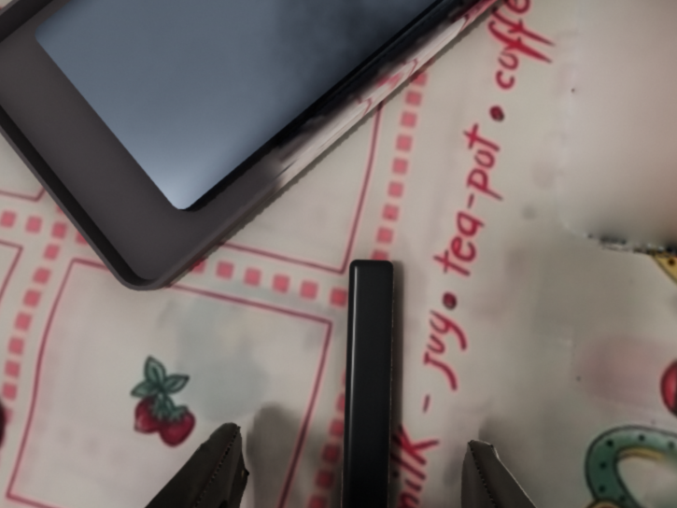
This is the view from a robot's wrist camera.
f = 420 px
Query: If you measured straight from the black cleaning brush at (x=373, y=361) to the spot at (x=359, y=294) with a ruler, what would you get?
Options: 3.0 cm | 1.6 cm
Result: 1.6 cm
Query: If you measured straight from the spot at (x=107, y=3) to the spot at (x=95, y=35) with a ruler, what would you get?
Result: 1.0 cm
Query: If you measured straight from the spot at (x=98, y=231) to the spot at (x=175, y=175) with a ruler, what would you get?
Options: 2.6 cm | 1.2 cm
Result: 2.6 cm
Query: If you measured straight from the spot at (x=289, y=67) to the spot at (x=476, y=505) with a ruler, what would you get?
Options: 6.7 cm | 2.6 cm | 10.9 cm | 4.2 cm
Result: 10.9 cm
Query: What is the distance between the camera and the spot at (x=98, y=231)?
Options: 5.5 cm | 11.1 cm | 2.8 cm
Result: 11.1 cm
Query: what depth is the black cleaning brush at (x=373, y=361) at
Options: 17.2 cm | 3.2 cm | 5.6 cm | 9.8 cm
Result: 9.8 cm
